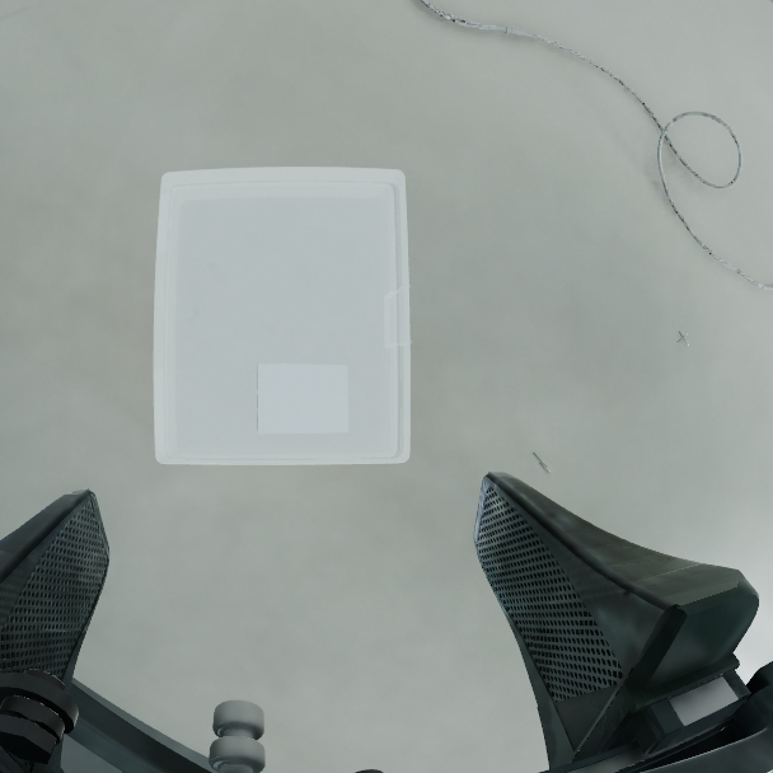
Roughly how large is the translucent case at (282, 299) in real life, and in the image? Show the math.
Actual size: about 10.6 cm
Opposite edges: (282, 166), (282, 465)
Apparent size = 465 - 166 = 299 px
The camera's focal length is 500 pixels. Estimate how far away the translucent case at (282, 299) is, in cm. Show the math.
Distance from the camera = focal length * actual size / apparent size = 500 * 10.6 / 299 = 17.7 cm
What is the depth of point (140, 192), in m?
0.195
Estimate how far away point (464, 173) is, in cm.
20.1
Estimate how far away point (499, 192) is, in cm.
20.2
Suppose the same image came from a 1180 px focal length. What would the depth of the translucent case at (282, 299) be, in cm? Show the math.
Distance from the camera = focal length * actual size / apparent size = 1180 * 10.6 / 299 = 41.8 cm
